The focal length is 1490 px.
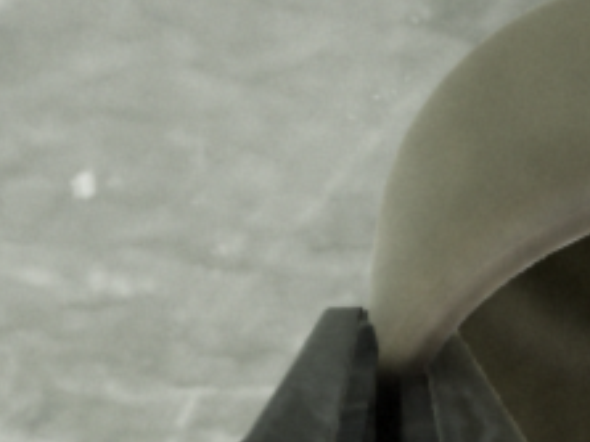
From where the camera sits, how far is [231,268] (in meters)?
0.25

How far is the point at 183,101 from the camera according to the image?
0.23m

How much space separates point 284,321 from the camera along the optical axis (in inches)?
9.97

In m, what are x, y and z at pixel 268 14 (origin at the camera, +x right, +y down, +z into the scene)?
(-0.004, -0.030, 0.222)

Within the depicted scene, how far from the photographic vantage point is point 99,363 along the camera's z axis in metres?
0.26

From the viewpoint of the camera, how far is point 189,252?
247 millimetres

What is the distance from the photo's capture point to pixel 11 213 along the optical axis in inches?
9.63

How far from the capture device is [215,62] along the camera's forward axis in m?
0.23

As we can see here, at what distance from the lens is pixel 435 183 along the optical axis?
14.0cm

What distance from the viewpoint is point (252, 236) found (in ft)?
0.80

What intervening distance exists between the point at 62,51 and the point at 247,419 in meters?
0.08

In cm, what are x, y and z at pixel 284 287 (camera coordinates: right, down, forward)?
(-0.2, 1.1, 24.9)

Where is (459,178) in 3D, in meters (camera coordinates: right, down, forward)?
(0.015, -0.004, 0.136)
